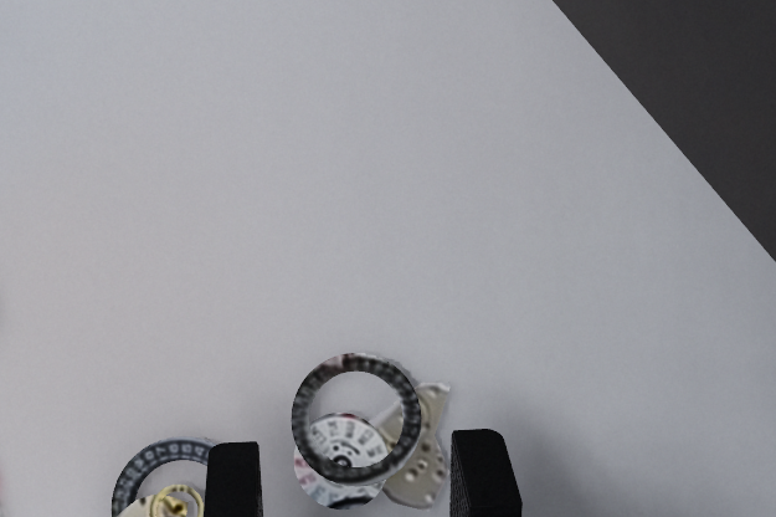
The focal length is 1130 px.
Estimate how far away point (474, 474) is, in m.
0.170
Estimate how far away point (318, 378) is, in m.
0.205
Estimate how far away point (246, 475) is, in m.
0.172
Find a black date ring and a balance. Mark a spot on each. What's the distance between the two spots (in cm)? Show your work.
Black date ring: pixel (350, 475), depth ≈ 20.0 cm
Balance: pixel (143, 516), depth ≈ 20.2 cm
Difference in the image plane ≈ 3.8 cm
Depth difference = 20.2 - 20.0 = 0.2 cm
Total distance = √(difference in the image plane² + depth difference²) = √(3.8² + 0.2²) = 3.8 cm
